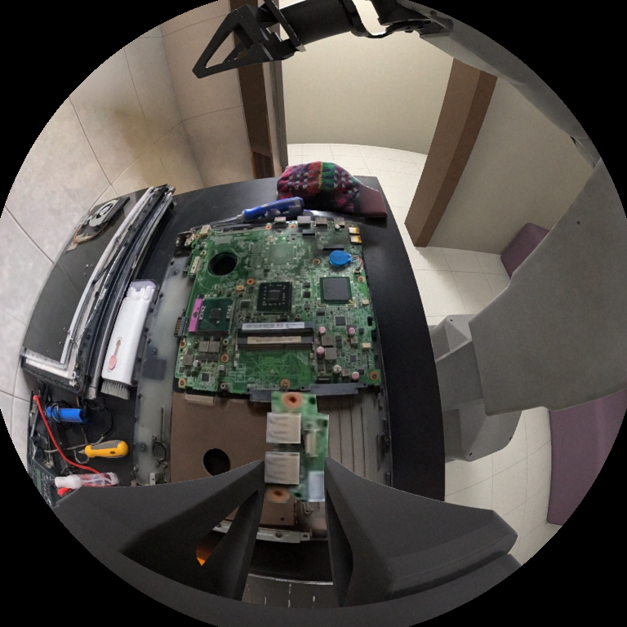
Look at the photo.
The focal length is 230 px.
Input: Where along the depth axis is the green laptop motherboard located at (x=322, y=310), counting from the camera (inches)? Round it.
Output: I'd estimate 8 in.
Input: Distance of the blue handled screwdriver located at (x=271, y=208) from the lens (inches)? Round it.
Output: 11 in, roughly.
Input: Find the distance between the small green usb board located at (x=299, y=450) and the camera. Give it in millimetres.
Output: It's about 84 mm away.
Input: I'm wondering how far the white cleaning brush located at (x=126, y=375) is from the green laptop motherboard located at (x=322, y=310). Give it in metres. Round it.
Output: ~0.21 m
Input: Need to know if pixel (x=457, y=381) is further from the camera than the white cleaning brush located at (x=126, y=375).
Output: Yes.
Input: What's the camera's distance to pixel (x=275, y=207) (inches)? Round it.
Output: Estimated at 11 in.
